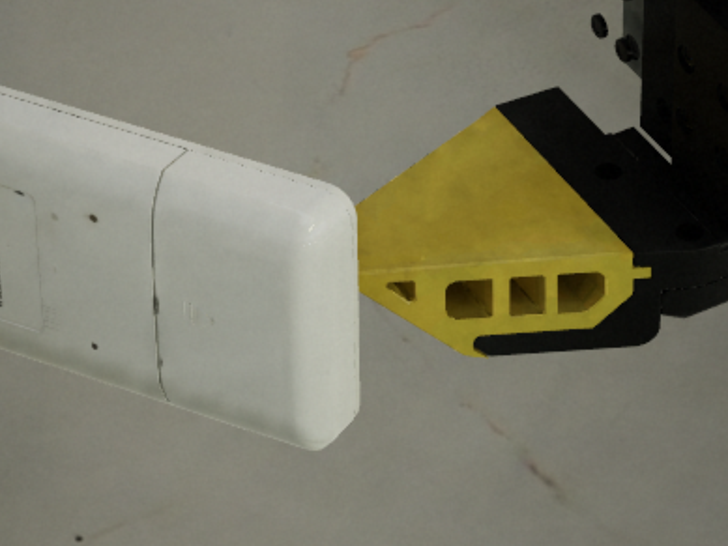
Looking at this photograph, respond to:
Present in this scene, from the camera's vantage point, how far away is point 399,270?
75.1 centimetres

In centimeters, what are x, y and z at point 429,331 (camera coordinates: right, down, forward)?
(1.4, 1.2, 76.2)

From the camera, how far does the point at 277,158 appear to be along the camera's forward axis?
3.032 ft

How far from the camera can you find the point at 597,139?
786 millimetres

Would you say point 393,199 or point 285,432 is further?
point 393,199

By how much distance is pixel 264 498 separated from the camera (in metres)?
0.850

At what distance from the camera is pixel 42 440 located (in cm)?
86.0

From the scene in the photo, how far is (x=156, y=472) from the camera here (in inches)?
33.63

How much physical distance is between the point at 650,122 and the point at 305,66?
0.179m

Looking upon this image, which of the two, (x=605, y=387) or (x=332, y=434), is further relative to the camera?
(x=605, y=387)

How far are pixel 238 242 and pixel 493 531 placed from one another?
0.186 m

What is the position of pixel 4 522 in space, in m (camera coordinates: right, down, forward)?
(-0.083, 0.057, 0.843)

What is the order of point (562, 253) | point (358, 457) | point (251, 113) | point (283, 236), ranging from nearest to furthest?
point (283, 236)
point (562, 253)
point (358, 457)
point (251, 113)

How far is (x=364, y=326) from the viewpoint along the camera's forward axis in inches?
34.92

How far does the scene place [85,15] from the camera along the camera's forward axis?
3.137ft

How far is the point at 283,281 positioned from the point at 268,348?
0.016 m

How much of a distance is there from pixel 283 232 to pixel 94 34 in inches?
11.33

